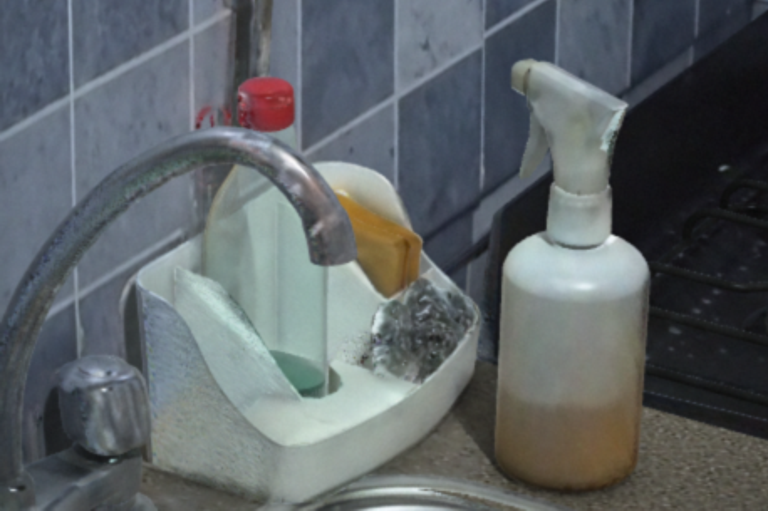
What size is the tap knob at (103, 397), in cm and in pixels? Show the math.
Actual size ≈ 5.2 cm
Opposite edges: (98, 355), (111, 455)
Apparent size = sqrt((111 - 98)^2 + (455 - 355)^2) = 101 px
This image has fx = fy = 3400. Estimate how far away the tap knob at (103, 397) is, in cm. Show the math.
Depth = focal length * actual size / apparent size = 3400 * 5.2 / 101 = 175.0 cm
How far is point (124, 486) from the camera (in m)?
1.757
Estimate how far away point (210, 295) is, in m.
1.836
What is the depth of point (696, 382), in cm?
198.2
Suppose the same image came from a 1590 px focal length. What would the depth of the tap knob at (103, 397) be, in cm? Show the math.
Depth = focal length * actual size / apparent size = 1590 * 5.2 / 101 = 81.9 cm
